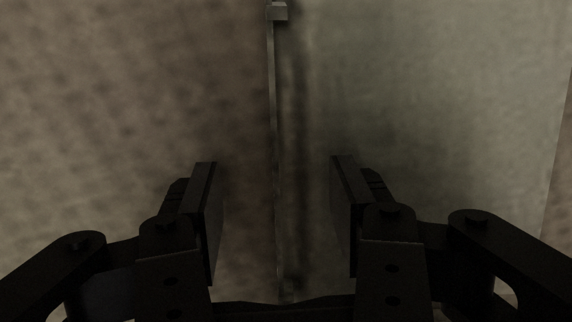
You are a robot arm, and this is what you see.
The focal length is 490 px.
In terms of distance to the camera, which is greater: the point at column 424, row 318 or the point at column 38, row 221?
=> point at column 38, row 221
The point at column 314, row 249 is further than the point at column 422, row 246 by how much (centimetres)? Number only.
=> 10
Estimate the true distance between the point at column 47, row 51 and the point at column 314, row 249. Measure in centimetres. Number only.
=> 12
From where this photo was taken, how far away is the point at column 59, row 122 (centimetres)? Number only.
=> 17
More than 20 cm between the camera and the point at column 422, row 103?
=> nope
